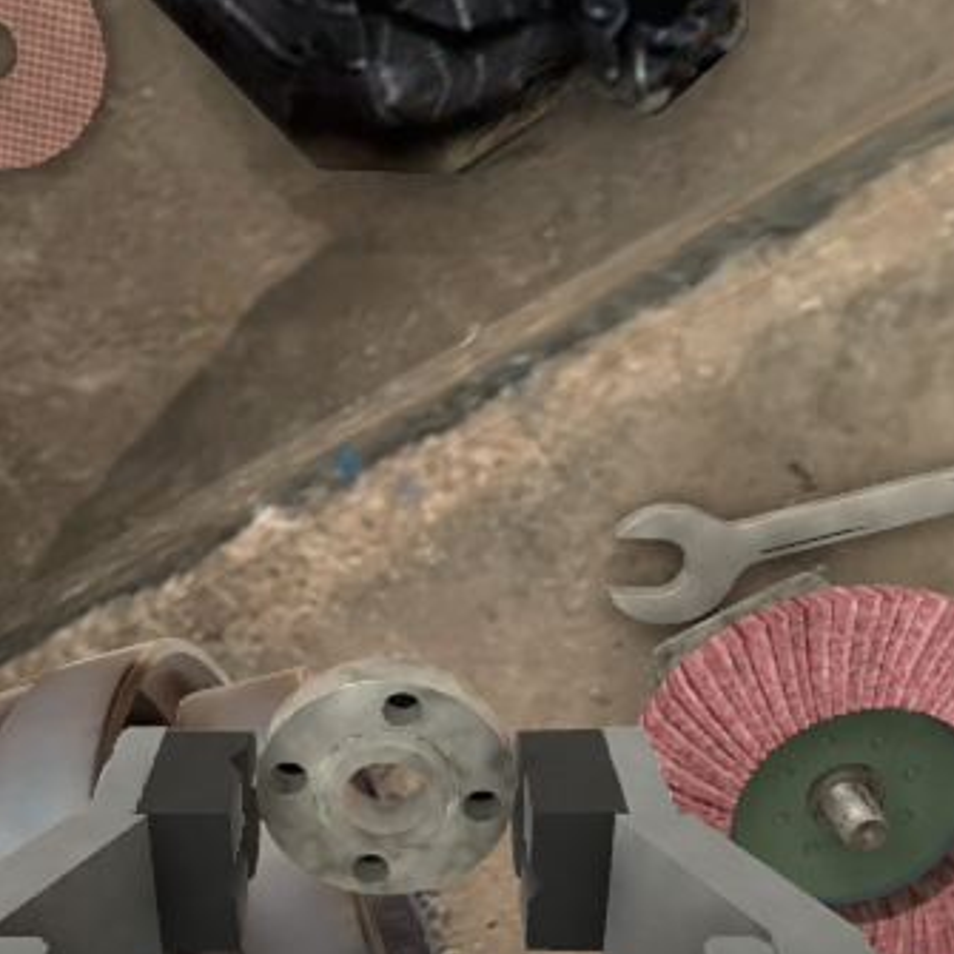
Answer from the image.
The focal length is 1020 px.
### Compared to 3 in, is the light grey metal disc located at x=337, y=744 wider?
No

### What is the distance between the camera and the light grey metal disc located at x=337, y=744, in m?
Roughly 0.11 m

